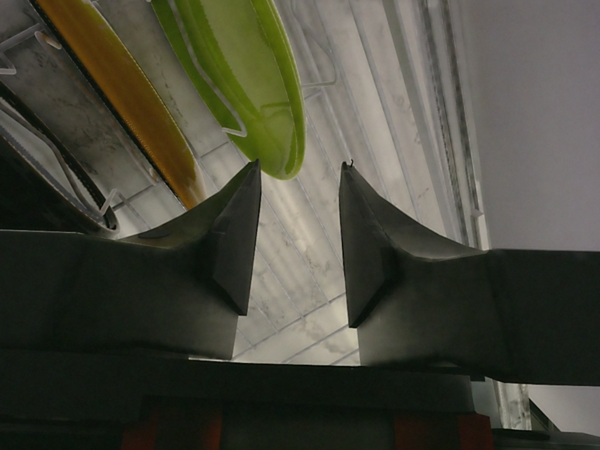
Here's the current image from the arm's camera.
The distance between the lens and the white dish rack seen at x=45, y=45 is 14.4 centimetres.
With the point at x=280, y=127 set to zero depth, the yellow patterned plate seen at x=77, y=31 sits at -9.0 centimetres.
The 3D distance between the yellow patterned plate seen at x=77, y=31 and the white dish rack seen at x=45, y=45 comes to 6.0 centimetres.
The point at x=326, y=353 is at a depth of 40.7 centimetres.
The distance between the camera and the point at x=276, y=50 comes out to 11.5 centimetres.
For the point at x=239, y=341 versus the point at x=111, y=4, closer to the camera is the point at x=111, y=4.
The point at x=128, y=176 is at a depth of 26.3 centimetres.
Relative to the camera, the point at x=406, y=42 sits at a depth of 15.7 centimetres.
